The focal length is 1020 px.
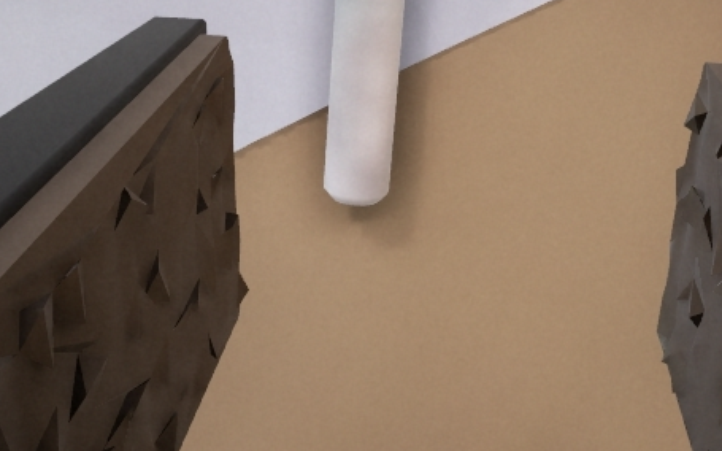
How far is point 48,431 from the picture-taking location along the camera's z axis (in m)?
0.047

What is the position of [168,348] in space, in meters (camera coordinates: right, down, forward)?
(-0.012, 0.008, 0.067)

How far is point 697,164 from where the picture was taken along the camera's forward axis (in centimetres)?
7.5

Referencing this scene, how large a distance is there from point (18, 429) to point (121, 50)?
0.033 m

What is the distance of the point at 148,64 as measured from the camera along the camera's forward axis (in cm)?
6.8

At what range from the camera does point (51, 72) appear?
0.162 m

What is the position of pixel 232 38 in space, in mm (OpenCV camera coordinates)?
(-20, -29, 159)

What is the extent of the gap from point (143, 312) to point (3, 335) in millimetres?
16

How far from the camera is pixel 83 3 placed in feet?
0.521

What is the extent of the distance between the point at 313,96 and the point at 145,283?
4.05 inches

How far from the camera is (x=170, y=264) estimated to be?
6.6 centimetres

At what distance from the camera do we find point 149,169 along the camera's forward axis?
0.060 metres

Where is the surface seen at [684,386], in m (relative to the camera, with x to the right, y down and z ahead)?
(0.024, 0.012, 0.073)

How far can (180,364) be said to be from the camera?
0.228 feet

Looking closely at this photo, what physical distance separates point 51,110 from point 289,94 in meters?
0.104

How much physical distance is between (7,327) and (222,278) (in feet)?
0.122

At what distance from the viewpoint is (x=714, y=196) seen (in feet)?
0.225
